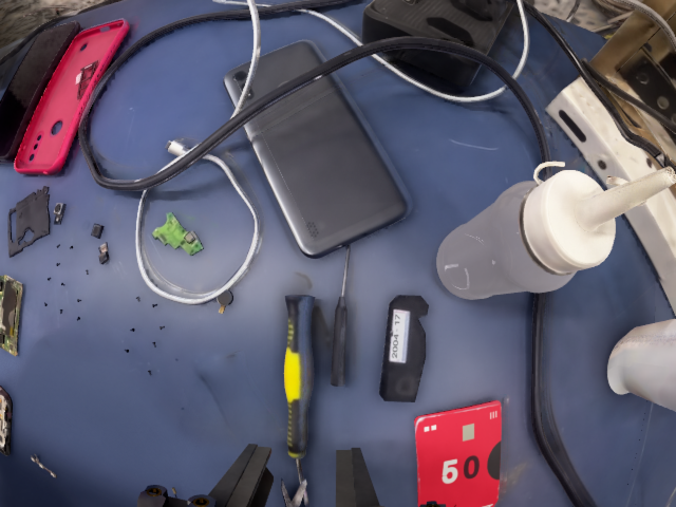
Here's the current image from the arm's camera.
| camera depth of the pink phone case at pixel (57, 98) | 0.229 m |
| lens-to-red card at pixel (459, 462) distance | 0.177 m |
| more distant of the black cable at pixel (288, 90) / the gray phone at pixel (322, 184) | The gray phone |
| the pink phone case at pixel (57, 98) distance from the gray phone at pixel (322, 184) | 0.285 m |
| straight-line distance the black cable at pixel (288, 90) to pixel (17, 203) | 0.273 m |
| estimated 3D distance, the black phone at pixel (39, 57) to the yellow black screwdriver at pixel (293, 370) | 0.402 m |
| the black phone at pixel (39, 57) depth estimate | 0.222 m |
